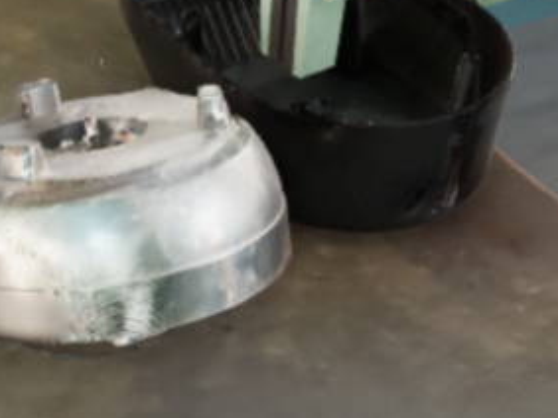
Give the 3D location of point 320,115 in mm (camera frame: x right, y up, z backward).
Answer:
(20, 46, -976)

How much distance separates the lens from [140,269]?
2.437 feet

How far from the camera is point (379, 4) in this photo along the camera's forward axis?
102.0cm

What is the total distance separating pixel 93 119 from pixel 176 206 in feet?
0.224

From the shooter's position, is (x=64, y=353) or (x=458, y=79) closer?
(x=64, y=353)

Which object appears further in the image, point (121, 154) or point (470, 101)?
point (470, 101)

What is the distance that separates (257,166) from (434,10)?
0.769 ft

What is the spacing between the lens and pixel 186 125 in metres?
0.795

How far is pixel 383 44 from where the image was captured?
1.021 meters

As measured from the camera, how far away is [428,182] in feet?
2.917

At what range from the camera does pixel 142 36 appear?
94.1 centimetres

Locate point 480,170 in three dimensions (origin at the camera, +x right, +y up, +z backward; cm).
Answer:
(9.3, 1.8, -91.7)

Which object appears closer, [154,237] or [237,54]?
[154,237]

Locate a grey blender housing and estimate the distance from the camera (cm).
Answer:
(81,229), 73.9 cm

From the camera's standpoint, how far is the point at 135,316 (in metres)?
0.747

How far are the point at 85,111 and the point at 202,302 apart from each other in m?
0.118

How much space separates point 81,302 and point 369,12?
1.097 feet

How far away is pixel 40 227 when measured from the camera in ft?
2.434
